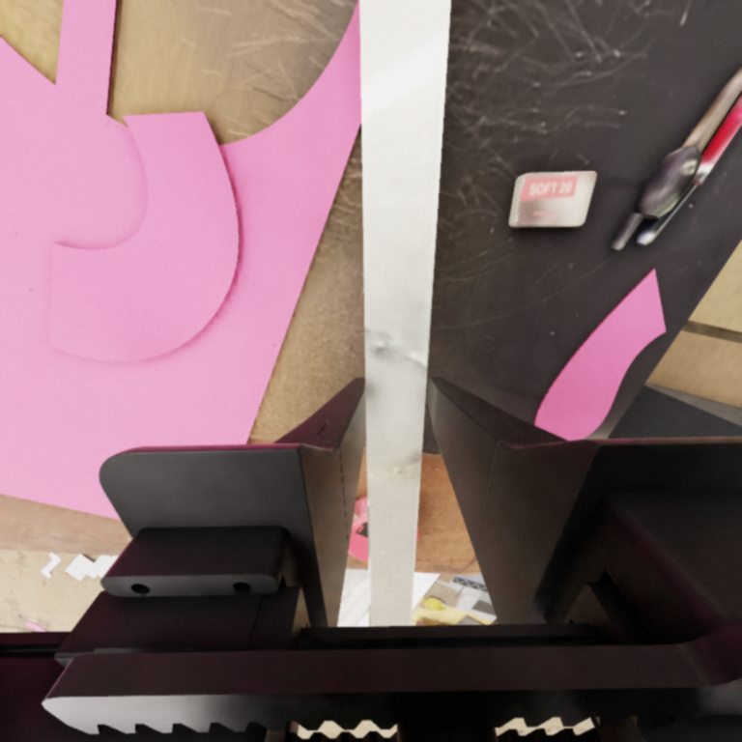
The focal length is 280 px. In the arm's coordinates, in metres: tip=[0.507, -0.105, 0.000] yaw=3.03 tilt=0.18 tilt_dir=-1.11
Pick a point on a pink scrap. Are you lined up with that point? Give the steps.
Pink scrap: at (570, 397)
Where the gripper would land: (394, 357)
Offset right in the picture ~ 0.108 m
Offset up in the picture ~ -0.028 m
Picture right, in the arm's axes = (cos(yaw), sin(yaw)) = (cos(3.03), sin(3.03)) = (-0.994, 0.111)
Picture up, in the arm's axes = (-sin(yaw), cos(yaw)) = (-0.111, -0.994)
Move = offset right * picture right + offset up * picture up = 0.108 * (-0.994, 0.111) + (-0.028) * (-0.111, -0.994) = (-0.104, 0.040) m
Target = tip + move = (0.507, -0.105) + (-0.104, 0.040) = (0.403, -0.065) m
Length of the move = sqrt((-0.104)**2 + 0.040**2) = 0.111 m
Lined up (within 0.02 m)? 0.111 >= 0.02, so no
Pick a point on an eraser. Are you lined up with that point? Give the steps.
Eraser: at (538, 209)
Where the gripper would land: (394, 357)
Offset right in the picture ~ 0.063 m
Offset up in the picture ~ 0.070 m
Picture right, in the arm's axes = (cos(yaw), sin(yaw)) = (cos(3.03), sin(3.03)) = (-0.994, 0.111)
Picture up, in the arm's axes = (-sin(yaw), cos(yaw)) = (-0.111, -0.994)
Move = offset right * picture right + offset up * picture up = 0.063 * (-0.994, 0.111) + 0.070 * (-0.111, -0.994) = (-0.070, -0.063) m
Target = tip + move = (0.507, -0.105) + (-0.070, -0.063) = (0.437, -0.168) m
Length of the move = sqrt((-0.070)**2 + (-0.063)**2) = 0.094 m
Lined up (within 0.02 m)? 0.094 >= 0.02, so no
